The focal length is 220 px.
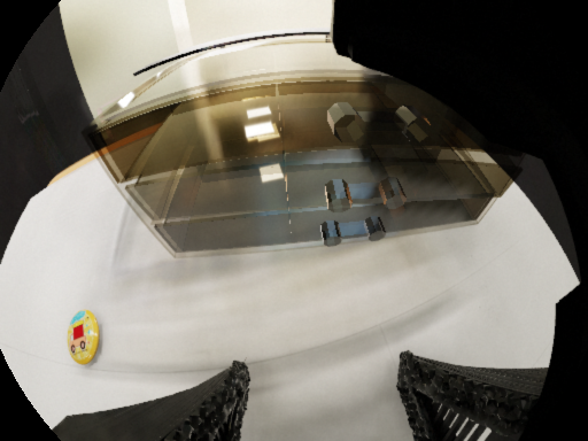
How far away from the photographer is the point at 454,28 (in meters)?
0.013

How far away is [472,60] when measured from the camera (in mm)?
13

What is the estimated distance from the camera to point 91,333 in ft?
0.294

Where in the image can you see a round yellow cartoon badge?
(80, 351)

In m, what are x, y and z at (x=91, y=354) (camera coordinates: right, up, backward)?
(-0.134, -0.089, -0.082)

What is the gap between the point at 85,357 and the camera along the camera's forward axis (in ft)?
0.258

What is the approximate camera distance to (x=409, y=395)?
62mm

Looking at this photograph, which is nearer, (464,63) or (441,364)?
(464,63)

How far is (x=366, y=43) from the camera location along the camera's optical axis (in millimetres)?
15

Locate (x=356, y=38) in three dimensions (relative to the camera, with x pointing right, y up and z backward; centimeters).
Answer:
(0.6, 1.6, -1.4)

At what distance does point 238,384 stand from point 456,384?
7.4 centimetres

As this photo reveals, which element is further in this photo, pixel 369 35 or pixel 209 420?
pixel 209 420

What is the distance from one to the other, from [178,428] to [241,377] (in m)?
0.048

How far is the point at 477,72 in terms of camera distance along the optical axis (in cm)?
1.1

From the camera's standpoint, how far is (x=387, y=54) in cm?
1.4

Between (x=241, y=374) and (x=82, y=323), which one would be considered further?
(x=82, y=323)
